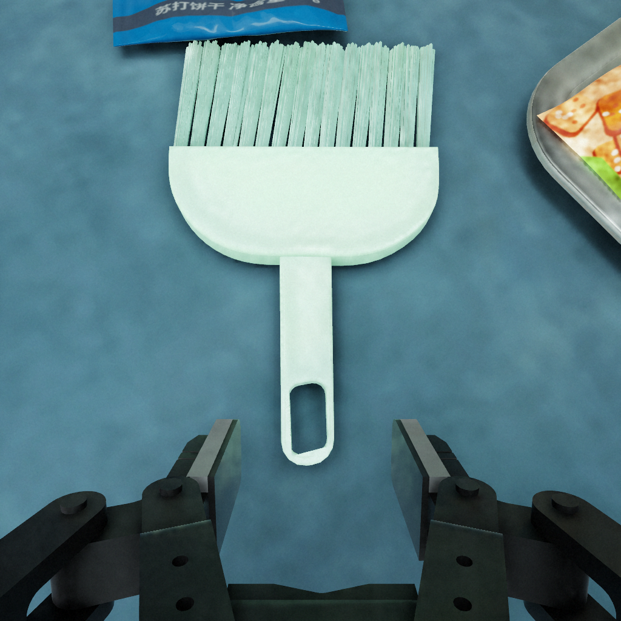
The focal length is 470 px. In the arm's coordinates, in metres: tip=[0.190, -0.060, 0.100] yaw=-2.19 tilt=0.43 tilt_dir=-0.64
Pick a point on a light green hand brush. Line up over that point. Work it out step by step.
Light green hand brush: pixel (310, 196)
Where the gripper would land: (315, 450)
Gap right in the picture ≈ -0.001 m
Gap up in the picture ≈ 0.101 m
Picture right, in the arm's axes = (cos(yaw), sin(yaw)) = (cos(-2.19), sin(-2.19)) = (-0.580, -0.814)
Picture up, in the arm's axes = (-sin(yaw), cos(yaw)) = (0.814, -0.580)
Move = gap right × picture right + gap up × picture up = -0.001 × (-0.580, -0.814) + 0.101 × (0.814, -0.580) = (0.083, -0.058) m
Target = tip + move = (0.190, -0.060) + (0.083, -0.058) = (0.273, -0.118) m
Length of the move = √(0.083² + (-0.058)²) = 0.101 m
Lined up before the move (within 0.02 m)? 0.101 ≥ 0.02, so no
